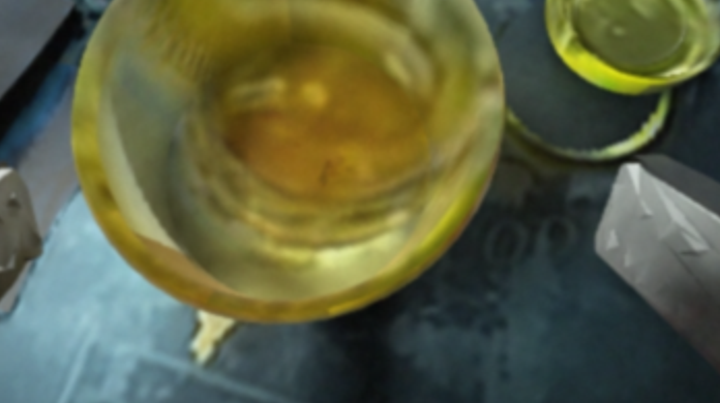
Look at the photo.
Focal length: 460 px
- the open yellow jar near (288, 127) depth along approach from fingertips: 1.3 inches
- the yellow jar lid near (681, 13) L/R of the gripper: right
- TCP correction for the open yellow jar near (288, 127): left 0.2 inches / up 0.0 inches
